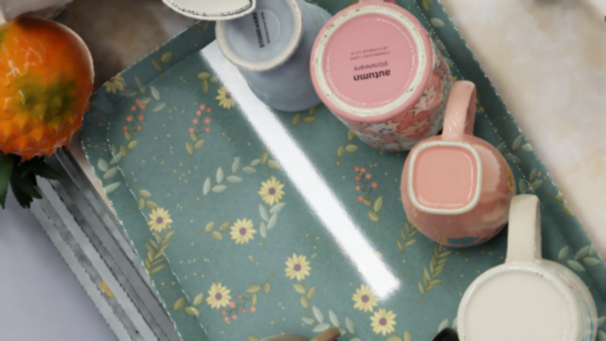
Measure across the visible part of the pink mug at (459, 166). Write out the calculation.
Physical span ≈ 7.6 cm
Edges: (400, 191), (497, 150)
Span in the image = √((497 − 400)² + (191 − 150)²) = 105 px
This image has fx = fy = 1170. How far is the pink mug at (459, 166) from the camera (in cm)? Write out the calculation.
Depth = focal length × physical span ÷ span in the image = 1170 × 7.6 ÷ 105 = 84.7 cm
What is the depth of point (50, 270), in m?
1.00
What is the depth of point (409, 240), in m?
0.90
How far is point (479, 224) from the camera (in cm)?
81.4
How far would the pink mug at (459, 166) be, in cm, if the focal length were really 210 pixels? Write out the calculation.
Depth = focal length × physical span ÷ span in the image = 210 × 7.6 ÷ 105 = 15.2 cm
